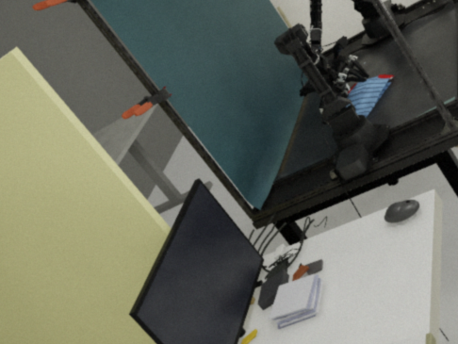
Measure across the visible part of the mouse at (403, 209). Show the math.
Real size ≈ 9.7 cm
Edges: (384, 215), (419, 206)
Apparent size = √((419 - 384)² + (215 - 206)²) = 36 px
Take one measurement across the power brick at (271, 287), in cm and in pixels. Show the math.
Real size ≈ 13.5 cm
Edges: (259, 306), (284, 269)
Apparent size = √((284 - 259)² + (306 - 269)²) = 45 px
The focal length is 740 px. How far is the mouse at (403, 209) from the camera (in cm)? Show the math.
Distance = focal length × real size / apparent size = 740 × 9.7 / 36 = 199.4 cm
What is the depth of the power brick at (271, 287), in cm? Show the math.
Distance = focal length × real size / apparent size = 740 × 13.5 / 45 = 222.0 cm
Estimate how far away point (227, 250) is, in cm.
212.9
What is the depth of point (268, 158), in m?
2.731
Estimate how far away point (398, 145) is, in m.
2.341
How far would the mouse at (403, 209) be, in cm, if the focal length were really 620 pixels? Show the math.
Distance = focal length × real size / apparent size = 620 × 9.7 / 36 = 167.1 cm
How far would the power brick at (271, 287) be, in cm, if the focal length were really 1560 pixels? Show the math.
Distance = focal length × real size / apparent size = 1560 × 13.5 / 45 = 468.0 cm
